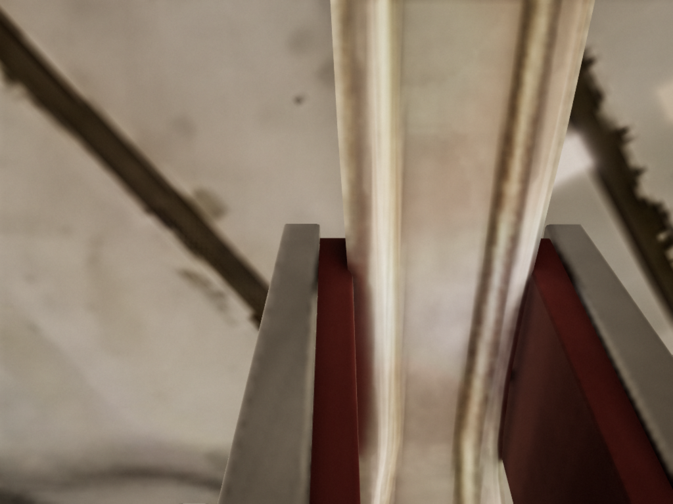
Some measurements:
Q: How far from the point at x=183, y=222 is the point at x=99, y=287?
A) 36 mm
B) 18 mm
C) 72 mm
A: A
Q: Depth reading at the point at x=142, y=106?
A) 98 mm
B) 189 mm
C) 27 mm
D) 51 mm
A: B
Q: How far from the camera would you say the point at x=126, y=111 is?
A) 395 mm
B) 189 mm
A: B
Q: Say the depth of the point at x=445, y=426.
A) 75 mm
B) 36 mm
C) 156 mm
A: A
